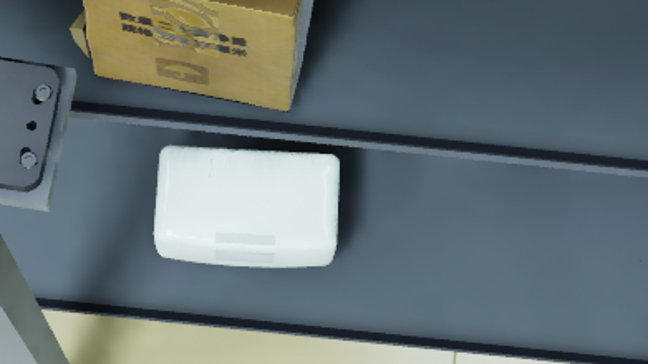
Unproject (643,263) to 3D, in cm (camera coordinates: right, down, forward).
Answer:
(37.2, 9.5, 182.3)

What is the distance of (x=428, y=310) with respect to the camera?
5.878ft

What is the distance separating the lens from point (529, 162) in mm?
1362

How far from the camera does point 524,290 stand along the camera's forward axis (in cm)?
180.5

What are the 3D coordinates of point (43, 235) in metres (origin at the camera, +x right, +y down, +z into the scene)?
(-0.322, 0.062, 1.792)

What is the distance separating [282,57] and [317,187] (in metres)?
0.482

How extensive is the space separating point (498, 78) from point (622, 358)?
1.786 feet

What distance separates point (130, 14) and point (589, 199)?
807 mm

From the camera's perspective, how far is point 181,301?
1778 mm

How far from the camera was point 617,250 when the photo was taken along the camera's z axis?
1.826 metres

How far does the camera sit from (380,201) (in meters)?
1.827

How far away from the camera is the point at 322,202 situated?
5.521 feet

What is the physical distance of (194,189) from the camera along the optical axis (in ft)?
5.509

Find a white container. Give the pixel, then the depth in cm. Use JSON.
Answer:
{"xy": [279, 219], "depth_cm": 167.5}

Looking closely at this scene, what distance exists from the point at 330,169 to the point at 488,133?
0.369 m

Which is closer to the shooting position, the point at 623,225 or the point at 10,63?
the point at 10,63
